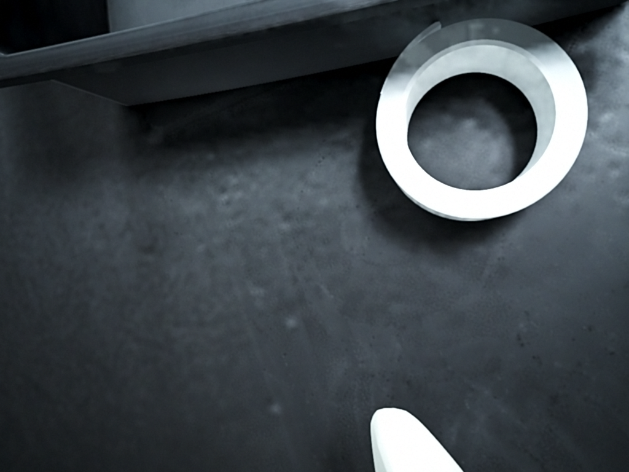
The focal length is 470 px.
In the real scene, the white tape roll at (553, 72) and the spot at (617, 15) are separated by 3.4 cm, point to point.
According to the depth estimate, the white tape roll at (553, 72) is 10.6 cm from the camera.
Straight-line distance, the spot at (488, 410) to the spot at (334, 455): 4.7 cm.
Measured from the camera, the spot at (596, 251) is 12.2 cm away.
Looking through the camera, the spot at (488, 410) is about 12.9 cm away.
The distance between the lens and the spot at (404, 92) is 11.4 cm.
